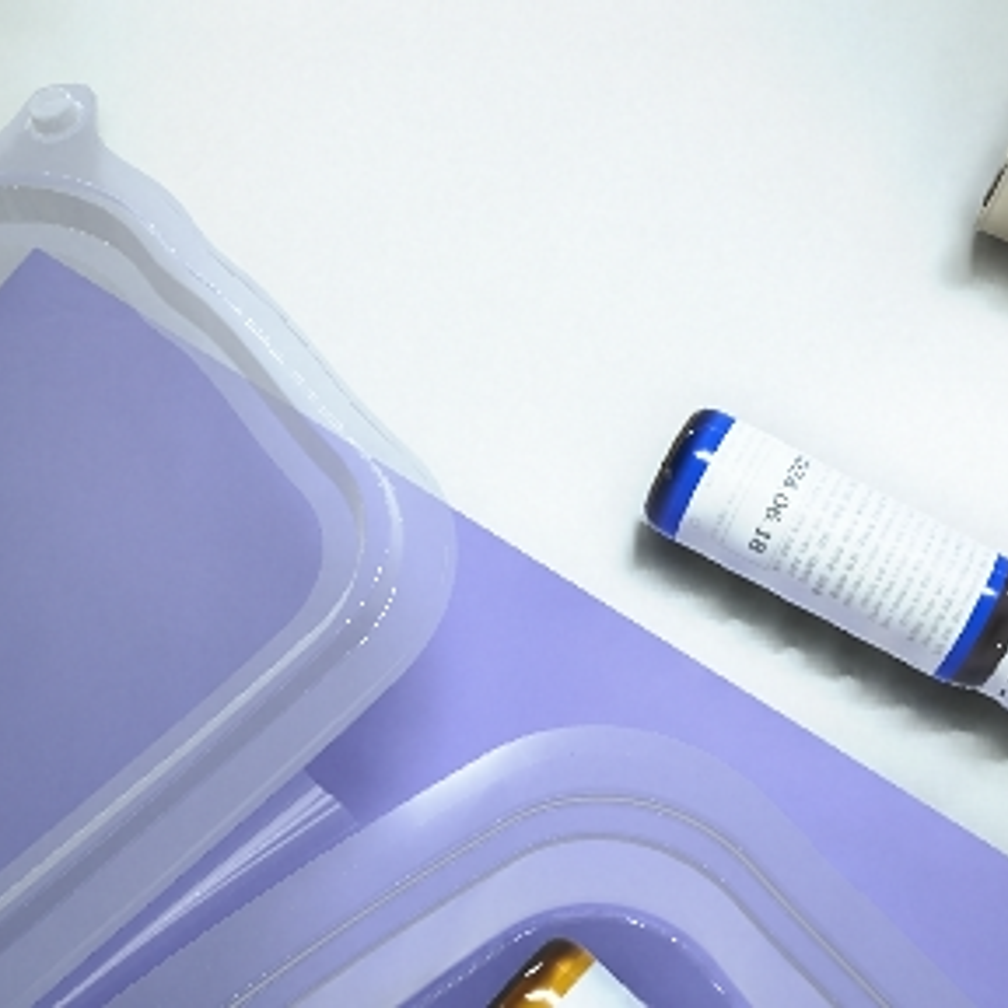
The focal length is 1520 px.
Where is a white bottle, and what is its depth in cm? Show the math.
Location: (747, 474)
Edge pixels: (807, 608), (871, 488)
Size in the image = sqrt((871 - 807)**2 + (608 - 488)**2) = 136 px
Real size ~ 2.3 cm
Distance = focal length * real size / size in the image = 1520 * 2.3 / 136 = 25.7 cm
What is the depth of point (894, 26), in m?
0.319
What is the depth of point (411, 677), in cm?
26.4
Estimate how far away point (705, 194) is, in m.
0.303
